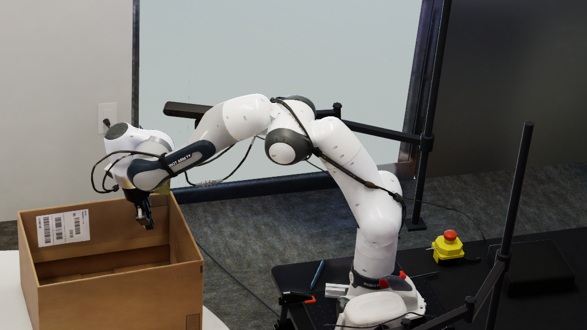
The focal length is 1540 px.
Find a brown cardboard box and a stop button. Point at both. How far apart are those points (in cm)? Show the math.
Brown cardboard box: at (109, 291), depth: about 414.0 cm
Stop button: at (449, 258), depth: about 445.1 cm
Difference in the image plane: about 96.1 cm
Depth difference = 445.1 - 414.0 = 31.1 cm
Total distance = sqrt(difference in the image plane^2 + depth difference^2) = sqrt(96.1^2 + 31.1^2) = 101.0 cm
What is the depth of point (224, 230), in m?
5.961
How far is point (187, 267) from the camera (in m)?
4.172
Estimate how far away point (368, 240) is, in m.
3.957
